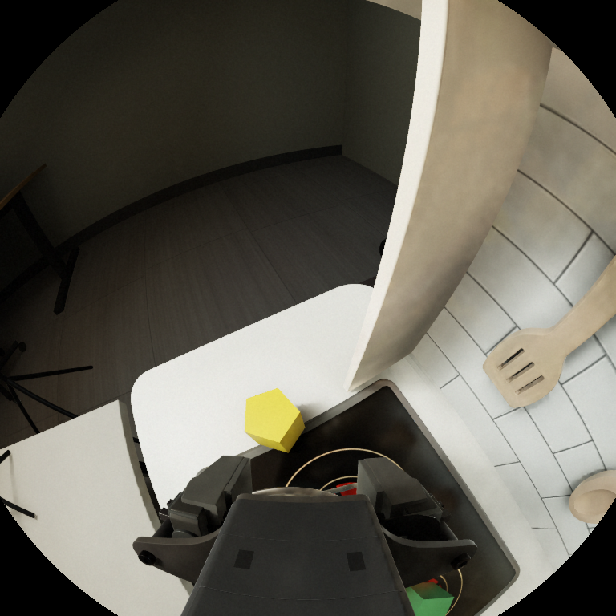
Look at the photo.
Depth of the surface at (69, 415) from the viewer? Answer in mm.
426
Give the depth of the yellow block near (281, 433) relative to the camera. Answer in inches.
5.8
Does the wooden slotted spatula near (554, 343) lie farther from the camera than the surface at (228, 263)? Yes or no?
No.
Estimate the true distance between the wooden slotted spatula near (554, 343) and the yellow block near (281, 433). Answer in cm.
16.3
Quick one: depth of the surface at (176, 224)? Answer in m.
1.333
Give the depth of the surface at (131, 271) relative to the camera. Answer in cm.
110.2
